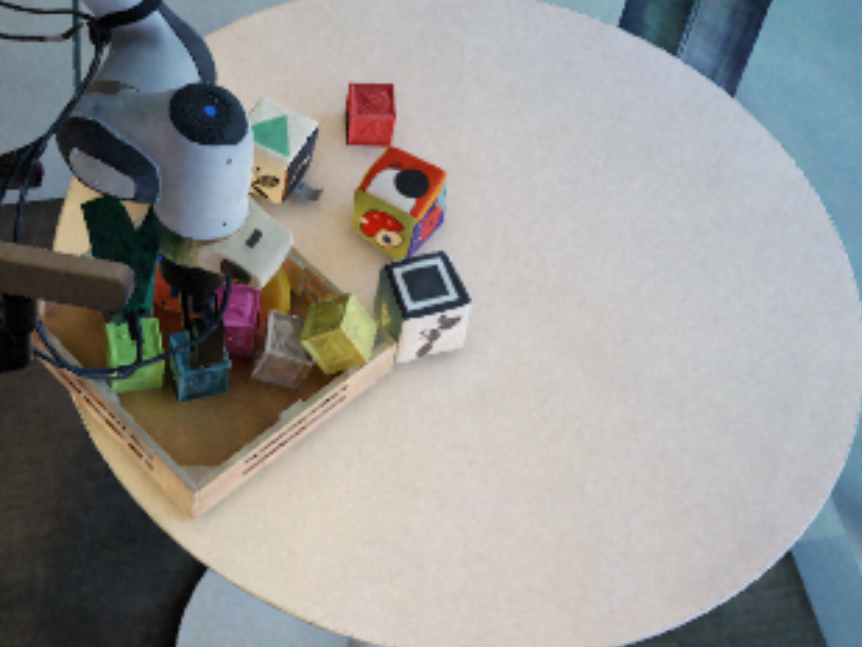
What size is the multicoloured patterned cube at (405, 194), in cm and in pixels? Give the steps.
Real size ~ 11.0 cm
Edges: (375, 245), (425, 161)
Size in pixels = sqrt((425 - 375)**2 + (245 - 161)**2) = 98 px
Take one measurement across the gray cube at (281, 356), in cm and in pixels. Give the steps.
Real size ~ 7.6 cm
Edges: (274, 384), (293, 315)
Size in pixels = sqrt((293 - 274)**2 + (384 - 315)**2) = 72 px
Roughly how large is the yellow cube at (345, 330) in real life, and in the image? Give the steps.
Real size ~ 8.2 cm
Edges: (302, 345), (373, 322)
Size in pixels = sqrt((373 - 302)**2 + (345 - 322)**2) = 75 px
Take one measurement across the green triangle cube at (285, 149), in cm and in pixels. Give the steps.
Real size ~ 10.4 cm
Edges: (285, 108), (285, 200)
Size in pixels = 200 - 108 = 92 px
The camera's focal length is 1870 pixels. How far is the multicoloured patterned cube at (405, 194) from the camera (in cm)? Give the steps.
Distance from the camera = focal length * real size / size in pixels = 1870 * 11.0 / 98 = 209.9 cm
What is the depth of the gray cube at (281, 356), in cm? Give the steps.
Distance from the camera = focal length * real size / size in pixels = 1870 * 7.6 / 72 = 197.4 cm
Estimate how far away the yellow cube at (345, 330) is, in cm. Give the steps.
Distance from the camera = focal length * real size / size in pixels = 1870 * 8.2 / 75 = 204.5 cm
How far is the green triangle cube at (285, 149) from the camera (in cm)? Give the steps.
Distance from the camera = focal length * real size / size in pixels = 1870 * 10.4 / 92 = 211.4 cm
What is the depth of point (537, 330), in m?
2.064
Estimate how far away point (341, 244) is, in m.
2.113
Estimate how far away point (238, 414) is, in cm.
195.2
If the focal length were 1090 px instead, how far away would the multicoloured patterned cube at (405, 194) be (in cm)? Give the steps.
Distance from the camera = focal length * real size / size in pixels = 1090 * 11.0 / 98 = 122.3 cm
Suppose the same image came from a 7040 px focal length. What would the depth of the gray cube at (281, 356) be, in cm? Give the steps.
Distance from the camera = focal length * real size / size in pixels = 7040 * 7.6 / 72 = 743.1 cm
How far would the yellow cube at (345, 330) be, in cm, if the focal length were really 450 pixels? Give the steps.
Distance from the camera = focal length * real size / size in pixels = 450 * 8.2 / 75 = 49.2 cm
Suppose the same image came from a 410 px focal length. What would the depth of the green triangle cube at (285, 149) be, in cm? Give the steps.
Distance from the camera = focal length * real size / size in pixels = 410 * 10.4 / 92 = 46.3 cm
